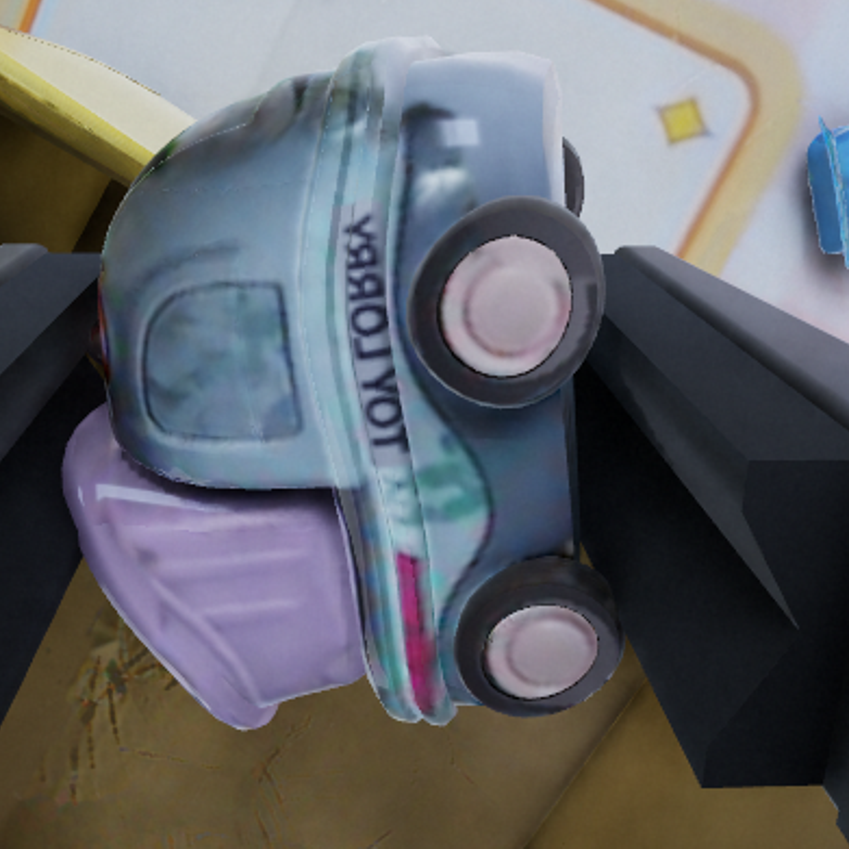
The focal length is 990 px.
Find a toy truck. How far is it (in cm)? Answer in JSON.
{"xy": [270, 370], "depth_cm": 7.6}
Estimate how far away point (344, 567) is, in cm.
8.7
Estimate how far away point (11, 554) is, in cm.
7.2
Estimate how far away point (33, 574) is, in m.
0.07
